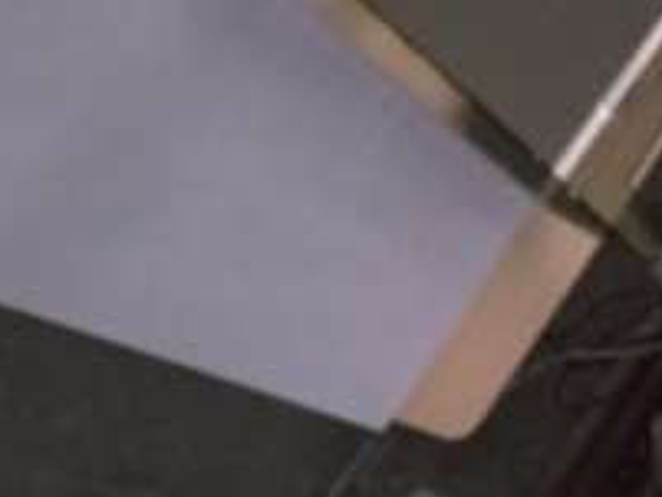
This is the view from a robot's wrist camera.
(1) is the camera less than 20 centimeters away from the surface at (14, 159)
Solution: No.
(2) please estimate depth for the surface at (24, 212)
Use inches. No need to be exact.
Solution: Around 11 inches.
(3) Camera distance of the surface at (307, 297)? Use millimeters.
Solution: Around 346 millimeters.
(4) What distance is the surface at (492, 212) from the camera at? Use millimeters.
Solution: Around 377 millimeters.
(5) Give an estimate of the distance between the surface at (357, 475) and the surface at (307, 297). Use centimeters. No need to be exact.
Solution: Around 103 centimeters.
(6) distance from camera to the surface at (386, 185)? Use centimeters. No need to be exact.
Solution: Around 34 centimeters.
